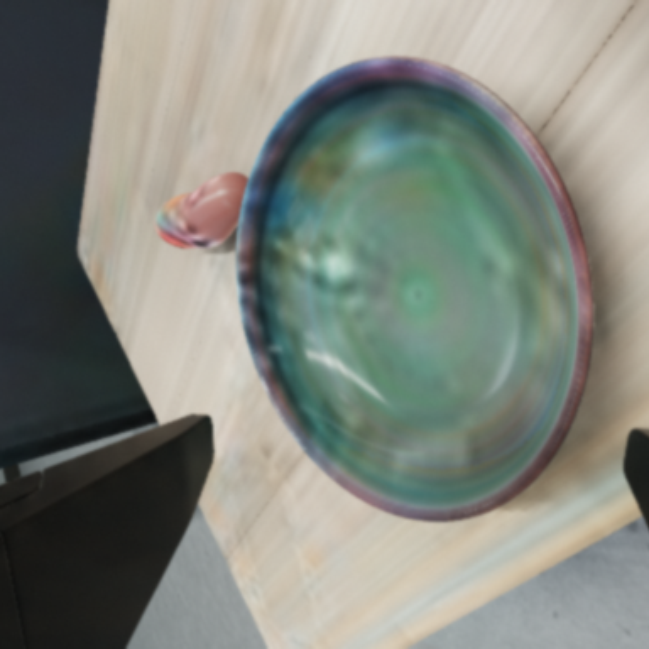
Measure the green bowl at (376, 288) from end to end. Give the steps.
True size ≈ 20.1 cm
Endpoints: (358, 61), (472, 516)
Apparent size = √((472 - 358)² + (516 - 61)²) = 469 px
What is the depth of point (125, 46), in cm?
47.5
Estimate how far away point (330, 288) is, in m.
0.304
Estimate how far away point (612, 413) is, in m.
0.213
